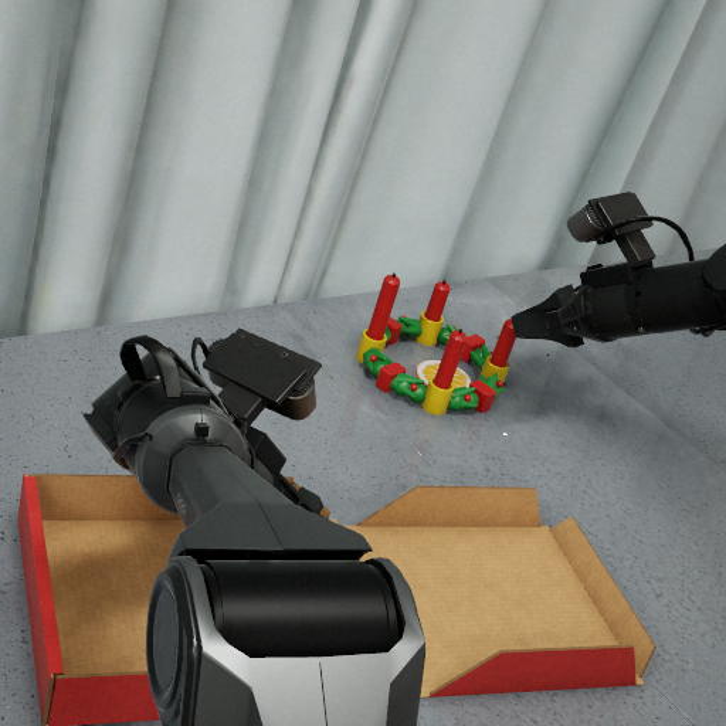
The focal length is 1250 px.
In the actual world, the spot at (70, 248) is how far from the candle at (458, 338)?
350 mm.

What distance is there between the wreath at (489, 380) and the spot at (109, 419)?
565 mm.

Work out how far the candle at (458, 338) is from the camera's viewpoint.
1118 mm.

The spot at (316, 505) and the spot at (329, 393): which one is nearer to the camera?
The spot at (316, 505).

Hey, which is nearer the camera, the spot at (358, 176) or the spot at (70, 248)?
The spot at (70, 248).

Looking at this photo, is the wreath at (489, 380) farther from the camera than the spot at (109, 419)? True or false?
True.

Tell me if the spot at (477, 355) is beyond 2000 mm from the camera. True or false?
False.

